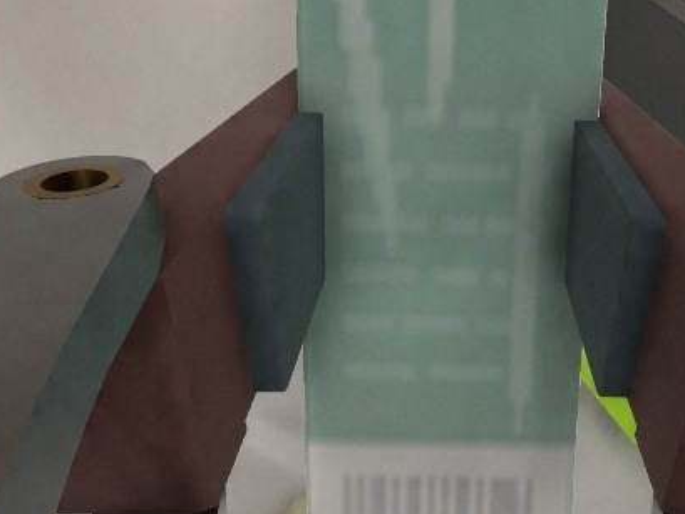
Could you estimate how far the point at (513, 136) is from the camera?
3.0 inches
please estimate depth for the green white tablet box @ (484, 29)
3.0 inches
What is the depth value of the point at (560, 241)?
3.1 inches
